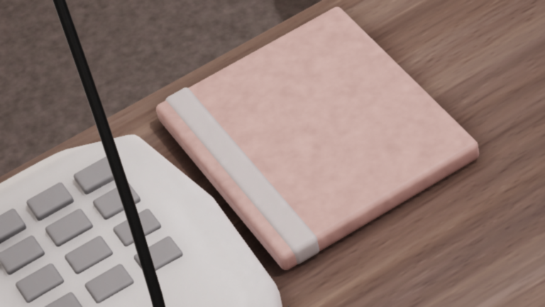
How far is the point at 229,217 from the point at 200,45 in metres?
1.15

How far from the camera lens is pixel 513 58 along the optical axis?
58.9 cm

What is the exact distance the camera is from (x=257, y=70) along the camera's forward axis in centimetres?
59.5

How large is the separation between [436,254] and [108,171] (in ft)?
0.35

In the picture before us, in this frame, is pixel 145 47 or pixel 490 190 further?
pixel 145 47

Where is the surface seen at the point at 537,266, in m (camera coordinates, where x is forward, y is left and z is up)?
(0.529, -0.080, -0.034)

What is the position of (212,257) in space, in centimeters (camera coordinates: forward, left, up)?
(52.5, 1.8, -3.1)

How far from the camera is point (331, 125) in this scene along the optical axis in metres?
0.57

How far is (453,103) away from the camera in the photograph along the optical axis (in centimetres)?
58.1

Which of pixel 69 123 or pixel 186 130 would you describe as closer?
pixel 186 130

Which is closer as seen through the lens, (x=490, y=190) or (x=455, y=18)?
(x=490, y=190)

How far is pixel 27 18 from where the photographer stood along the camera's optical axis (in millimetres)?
1779

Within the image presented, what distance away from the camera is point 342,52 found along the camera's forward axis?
59.4cm

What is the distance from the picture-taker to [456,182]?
55.7cm

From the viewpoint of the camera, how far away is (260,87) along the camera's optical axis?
0.59m

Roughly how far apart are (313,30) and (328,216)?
0.276 ft

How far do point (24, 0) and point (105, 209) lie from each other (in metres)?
1.28
